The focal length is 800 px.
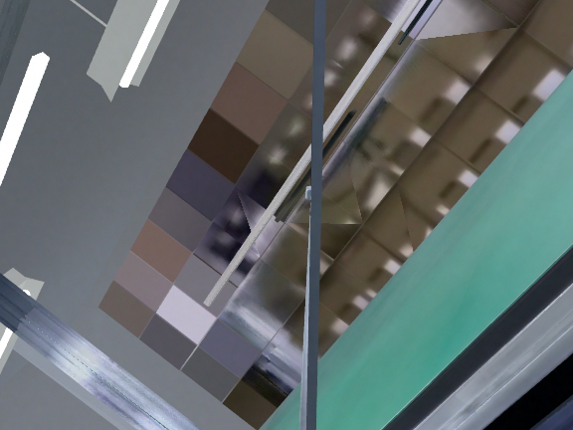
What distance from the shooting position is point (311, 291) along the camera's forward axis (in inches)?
2.43

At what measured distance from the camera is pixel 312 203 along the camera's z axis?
0.06 meters

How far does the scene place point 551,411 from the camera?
1.44m

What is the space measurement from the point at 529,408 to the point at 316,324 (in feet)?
4.96

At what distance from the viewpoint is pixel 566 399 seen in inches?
55.92

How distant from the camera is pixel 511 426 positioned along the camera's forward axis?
1.50m

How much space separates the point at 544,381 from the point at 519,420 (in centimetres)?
10.5

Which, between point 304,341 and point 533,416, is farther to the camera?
point 533,416

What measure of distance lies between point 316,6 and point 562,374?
1.47 meters

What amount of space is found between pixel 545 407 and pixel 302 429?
141.0 centimetres

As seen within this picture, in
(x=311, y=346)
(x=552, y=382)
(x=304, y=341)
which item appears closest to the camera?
(x=311, y=346)

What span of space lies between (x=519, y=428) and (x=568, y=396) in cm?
12.7

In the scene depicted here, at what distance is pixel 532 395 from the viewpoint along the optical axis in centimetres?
145.2

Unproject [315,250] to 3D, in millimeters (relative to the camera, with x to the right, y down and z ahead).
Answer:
(2, 3, 61)

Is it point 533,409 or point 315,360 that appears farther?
point 533,409

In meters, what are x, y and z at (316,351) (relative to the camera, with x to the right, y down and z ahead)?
(0.002, 0.011, 0.063)

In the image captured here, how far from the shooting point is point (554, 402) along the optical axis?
1.44 metres

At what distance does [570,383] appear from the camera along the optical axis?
141.1cm

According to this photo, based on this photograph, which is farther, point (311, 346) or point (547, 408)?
point (547, 408)

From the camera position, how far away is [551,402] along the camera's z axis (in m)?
1.44

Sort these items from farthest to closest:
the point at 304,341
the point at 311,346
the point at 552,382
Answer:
the point at 552,382 > the point at 304,341 > the point at 311,346

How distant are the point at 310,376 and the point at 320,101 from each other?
22 millimetres

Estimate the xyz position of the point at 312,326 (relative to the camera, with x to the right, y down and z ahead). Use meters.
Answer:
(0.002, 0.009, 0.062)
